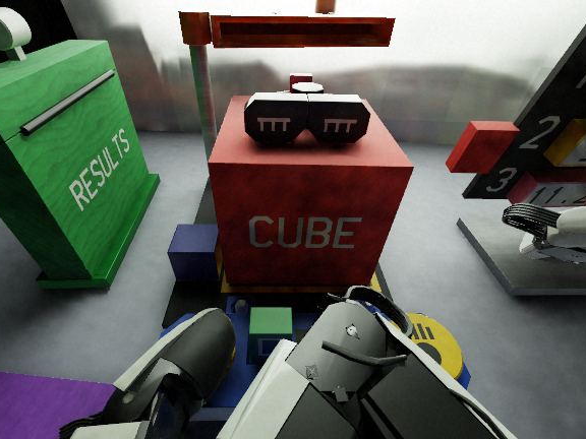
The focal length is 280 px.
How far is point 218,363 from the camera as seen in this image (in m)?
0.117

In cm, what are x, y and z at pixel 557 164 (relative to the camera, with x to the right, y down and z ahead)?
(16.6, -3.5, 18.7)

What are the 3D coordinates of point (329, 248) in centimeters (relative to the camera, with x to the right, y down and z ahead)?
(2.2, 1.8, 18.0)

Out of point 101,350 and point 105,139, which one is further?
point 105,139

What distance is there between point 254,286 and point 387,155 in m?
0.120

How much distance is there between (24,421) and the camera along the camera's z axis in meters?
0.129

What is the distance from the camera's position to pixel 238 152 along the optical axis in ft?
0.477

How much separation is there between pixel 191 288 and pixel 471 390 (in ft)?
0.586

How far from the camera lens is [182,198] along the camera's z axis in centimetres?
27.8

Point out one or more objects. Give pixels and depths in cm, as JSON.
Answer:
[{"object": "black goggles", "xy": [277, 124], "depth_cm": 14.9}, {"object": "blue block", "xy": [190, 255], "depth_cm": 18.2}, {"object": "cube cover", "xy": [317, 211], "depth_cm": 16.0}]

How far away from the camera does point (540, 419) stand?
154mm

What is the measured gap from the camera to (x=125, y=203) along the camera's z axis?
9.35 inches

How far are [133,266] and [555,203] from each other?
1.039 feet

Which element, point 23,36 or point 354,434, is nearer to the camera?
point 354,434

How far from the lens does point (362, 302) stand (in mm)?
184

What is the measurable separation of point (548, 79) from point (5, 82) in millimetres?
275

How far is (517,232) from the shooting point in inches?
10.02

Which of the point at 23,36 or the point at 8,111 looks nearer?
the point at 8,111
